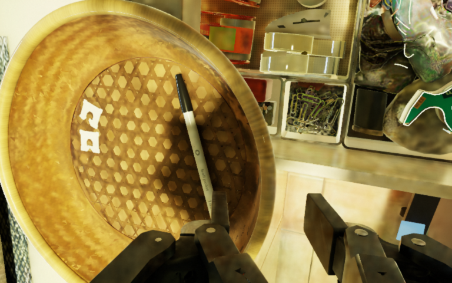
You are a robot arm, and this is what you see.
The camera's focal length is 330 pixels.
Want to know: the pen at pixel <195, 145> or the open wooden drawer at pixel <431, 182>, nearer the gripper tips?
pen

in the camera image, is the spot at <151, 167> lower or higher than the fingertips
higher

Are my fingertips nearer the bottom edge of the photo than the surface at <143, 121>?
yes

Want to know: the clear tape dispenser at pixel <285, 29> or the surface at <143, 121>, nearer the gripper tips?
surface at <143, 121>

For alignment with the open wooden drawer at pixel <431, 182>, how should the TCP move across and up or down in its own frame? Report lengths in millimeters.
right: 172, then down: 35

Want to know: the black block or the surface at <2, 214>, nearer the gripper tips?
black block

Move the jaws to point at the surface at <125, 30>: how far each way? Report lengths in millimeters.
left: 91, then up: 95

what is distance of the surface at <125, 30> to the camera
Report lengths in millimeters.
251

